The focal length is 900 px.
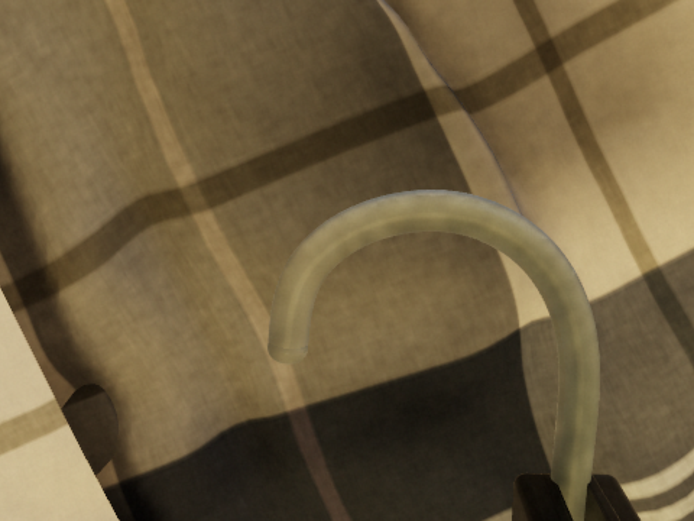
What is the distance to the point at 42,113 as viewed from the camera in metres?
0.260

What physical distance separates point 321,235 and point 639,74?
17.9 cm

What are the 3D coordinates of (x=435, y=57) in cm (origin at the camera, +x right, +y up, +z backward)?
(2.7, 6.1, -27.0)

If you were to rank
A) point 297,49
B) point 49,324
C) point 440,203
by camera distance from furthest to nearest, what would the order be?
point 49,324 → point 297,49 → point 440,203

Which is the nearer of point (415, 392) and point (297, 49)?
point (297, 49)

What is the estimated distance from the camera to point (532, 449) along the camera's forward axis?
0.293 meters

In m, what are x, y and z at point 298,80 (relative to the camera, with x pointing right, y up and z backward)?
(-0.014, 0.051, -0.256)

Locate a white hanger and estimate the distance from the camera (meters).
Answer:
(376, 226), 0.142 meters

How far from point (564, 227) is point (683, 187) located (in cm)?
4.1

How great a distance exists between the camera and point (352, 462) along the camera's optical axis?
28.3cm

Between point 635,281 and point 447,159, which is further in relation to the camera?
point 635,281

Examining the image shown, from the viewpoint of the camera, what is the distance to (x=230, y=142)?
0.259m

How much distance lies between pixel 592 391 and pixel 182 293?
0.163 metres

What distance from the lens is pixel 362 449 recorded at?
28.1 centimetres

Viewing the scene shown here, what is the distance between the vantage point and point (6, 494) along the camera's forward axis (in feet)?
0.820

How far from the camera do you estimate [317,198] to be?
26.9 centimetres

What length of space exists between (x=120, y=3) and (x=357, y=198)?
87mm

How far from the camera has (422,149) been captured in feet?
0.882
